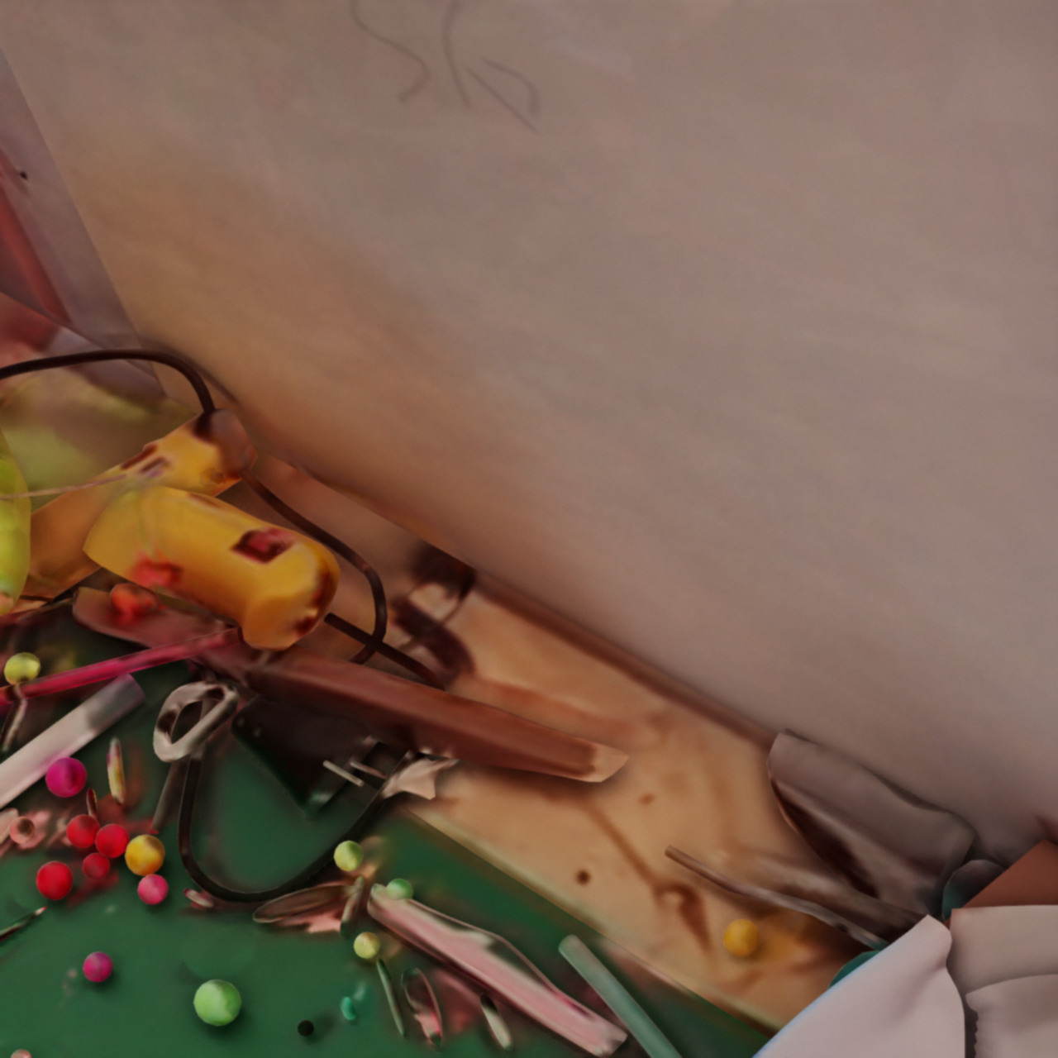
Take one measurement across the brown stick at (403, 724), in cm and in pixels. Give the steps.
True size: about 2.2 cm
Edges: (396, 747), (416, 682)
Size in pixels = sqrt((416 - 396)^2 + (747 - 682)^2) = 68 px
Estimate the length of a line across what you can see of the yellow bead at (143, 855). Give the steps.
True size: about 1.2 cm
Edges: (139, 875), (149, 835)
Size in pixels = sqrt((149 - 139)^2 + (875 - 835)^2) = 41 px
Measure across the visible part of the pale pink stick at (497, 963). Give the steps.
True size: about 1.4 cm
Edges: (485, 985), (510, 943)
Size in pixels = sqrt((510 - 485)^2 + (985 - 943)^2) = 49 px
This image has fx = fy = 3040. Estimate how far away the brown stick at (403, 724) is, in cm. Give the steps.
Distance = focal length * true size / size in pixels = 3040 * 2.2 / 68 = 98.4 cm
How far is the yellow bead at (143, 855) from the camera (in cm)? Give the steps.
Distance = focal length * true size / size in pixels = 3040 * 1.2 / 41 = 89.0 cm
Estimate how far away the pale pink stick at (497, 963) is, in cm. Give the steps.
Distance = focal length * true size / size in pixels = 3040 * 1.4 / 49 = 86.9 cm
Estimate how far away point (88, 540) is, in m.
0.981
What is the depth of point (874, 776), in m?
0.865
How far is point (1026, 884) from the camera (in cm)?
81.4
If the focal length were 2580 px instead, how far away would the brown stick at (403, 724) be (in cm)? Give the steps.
Distance = focal length * true size / size in pixels = 2580 * 2.2 / 68 = 83.5 cm
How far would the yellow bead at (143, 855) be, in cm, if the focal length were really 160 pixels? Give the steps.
Distance = focal length * true size / size in pixels = 160 * 1.2 / 41 = 4.7 cm
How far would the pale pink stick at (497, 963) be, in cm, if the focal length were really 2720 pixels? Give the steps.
Distance = focal length * true size / size in pixels = 2720 * 1.4 / 49 = 77.7 cm
